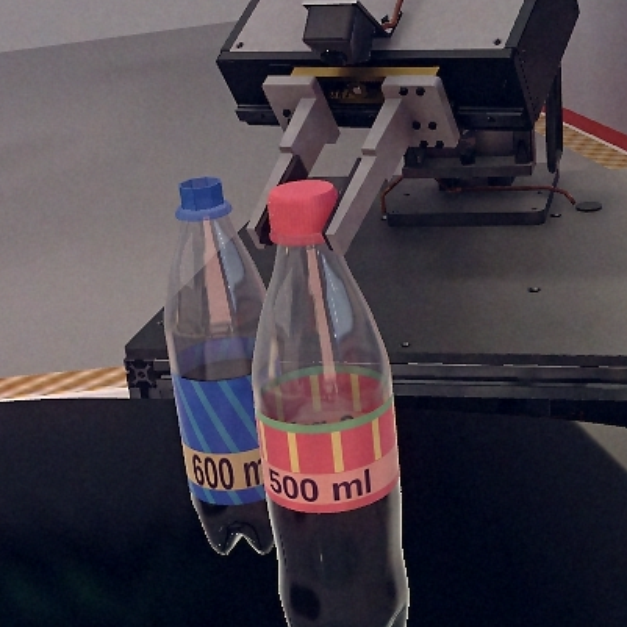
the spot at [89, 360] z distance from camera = 208.3 cm
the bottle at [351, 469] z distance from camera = 54.9 cm
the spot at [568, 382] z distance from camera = 100.4 cm
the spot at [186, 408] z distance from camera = 71.8 cm
